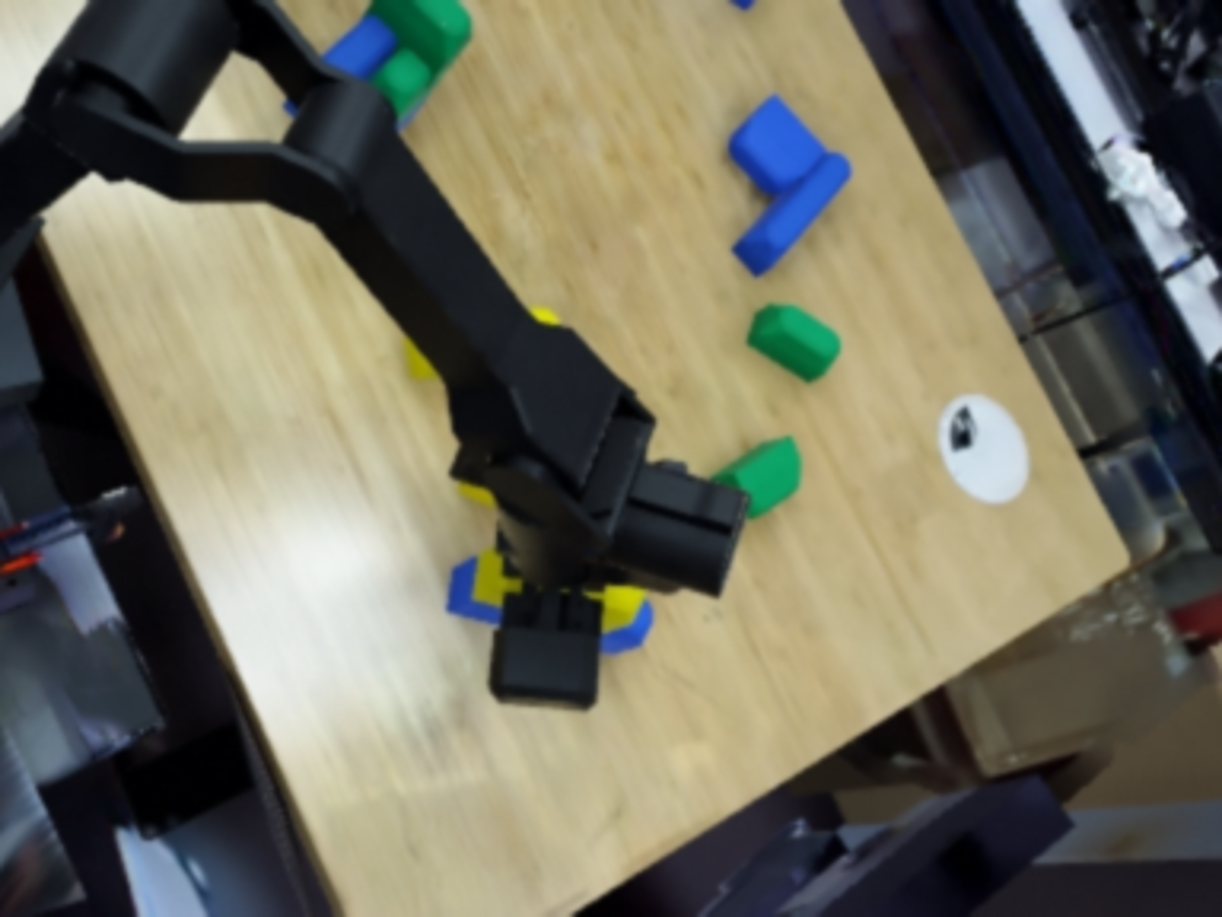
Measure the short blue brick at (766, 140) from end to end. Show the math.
Physical span ≈ 6.6 cm
Opposite edges: (745, 117), (801, 178)
Apparent span = √((801 − 745)² + (178 − 117)²) = 83 px
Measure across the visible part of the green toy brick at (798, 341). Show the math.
Physical span ≈ 7.0 cm
Opposite edges: (754, 314), (830, 362)
Apparent span = √((830 − 754)² + (362 − 314)²) = 90 px
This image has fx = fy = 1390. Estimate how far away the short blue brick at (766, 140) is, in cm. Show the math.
Distance = focal length × physical span ÷ apparent span = 1390 × 6.6 ÷ 83 = 110.5 cm
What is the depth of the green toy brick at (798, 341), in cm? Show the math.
Distance = focal length × physical span ÷ apparent span = 1390 × 7.0 ÷ 90 = 108.1 cm
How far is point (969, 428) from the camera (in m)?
1.157
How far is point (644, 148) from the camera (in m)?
1.109
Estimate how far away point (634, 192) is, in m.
1.093
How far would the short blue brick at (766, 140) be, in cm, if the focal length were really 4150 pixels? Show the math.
Distance = focal length × physical span ÷ apparent span = 4150 × 6.6 ÷ 83 = 330.0 cm
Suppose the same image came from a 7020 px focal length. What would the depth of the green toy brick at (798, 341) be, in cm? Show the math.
Distance = focal length × physical span ÷ apparent span = 7020 × 7.0 ÷ 90 = 546.0 cm
